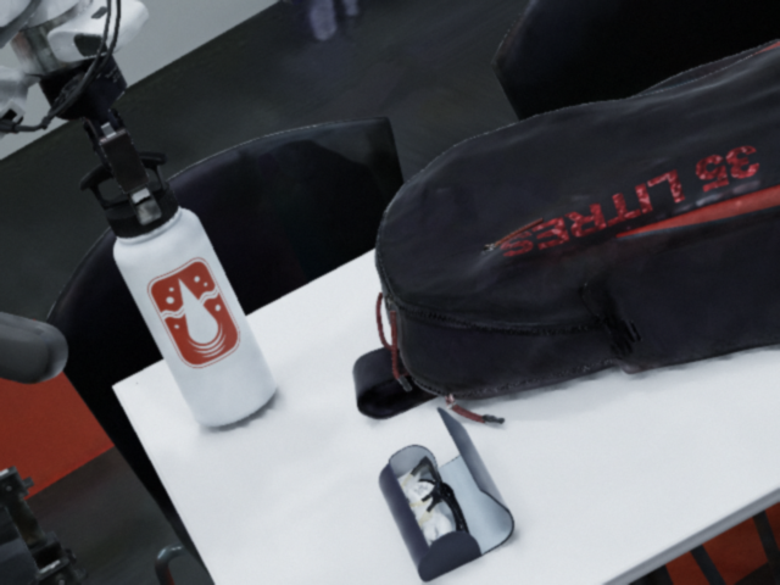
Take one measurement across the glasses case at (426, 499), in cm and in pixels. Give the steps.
Physical size: about 9.6 cm
Opposite edges: (393, 517), (486, 468)
Size in the image = sqrt((486 - 393)^2 + (517 - 468)^2) = 105 px
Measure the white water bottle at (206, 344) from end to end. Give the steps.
Physical size: about 21.4 cm
Opposite edges: (152, 230), (242, 418)
Size in the image = sqrt((242 - 152)^2 + (418 - 230)^2) = 208 px
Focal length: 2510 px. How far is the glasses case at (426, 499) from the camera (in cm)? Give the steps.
Depth = focal length * physical size / size in the image = 2510 * 9.6 / 105 = 229.5 cm
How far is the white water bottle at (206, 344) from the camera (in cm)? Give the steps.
Depth = focal length * physical size / size in the image = 2510 * 21.4 / 208 = 258.2 cm
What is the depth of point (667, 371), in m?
2.267
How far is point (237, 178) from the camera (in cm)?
288.7
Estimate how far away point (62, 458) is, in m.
4.159
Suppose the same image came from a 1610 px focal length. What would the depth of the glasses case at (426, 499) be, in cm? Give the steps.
Depth = focal length * physical size / size in the image = 1610 * 9.6 / 105 = 147.2 cm
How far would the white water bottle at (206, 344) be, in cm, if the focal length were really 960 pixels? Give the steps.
Depth = focal length * physical size / size in the image = 960 * 21.4 / 208 = 98.8 cm
